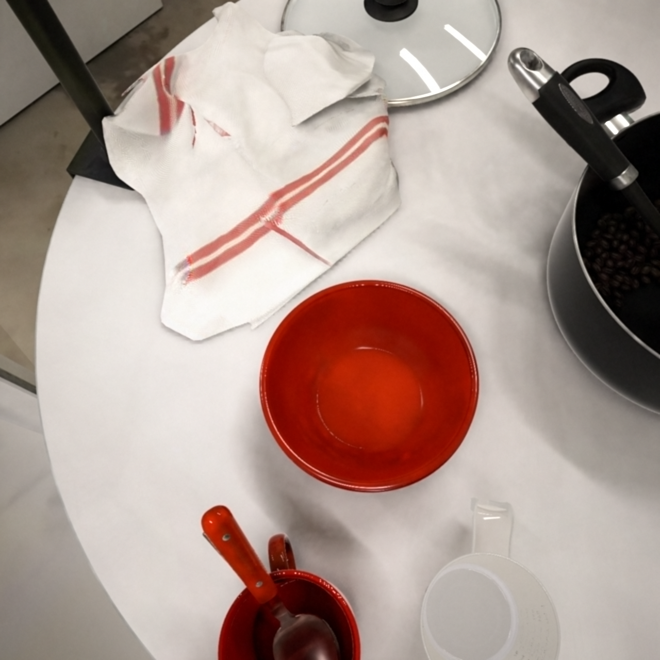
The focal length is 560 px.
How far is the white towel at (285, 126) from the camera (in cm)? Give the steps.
Actual size: about 28.6 cm
Edges: (160, 233), (372, 53)
Apparent size = sqrt((372 - 160)^2 + (233 - 53)^2) = 278 px
Distance from the camera = focal length * actual size / apparent size = 560 * 28.6 / 278 = 57.6 cm
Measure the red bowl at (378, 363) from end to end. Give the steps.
Actual size: about 16.2 cm
Edges: (259, 385), (479, 385)
Apparent size = 479 - 259 = 220 px
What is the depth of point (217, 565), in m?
0.44
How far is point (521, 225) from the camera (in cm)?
53.3
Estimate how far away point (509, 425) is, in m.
0.46
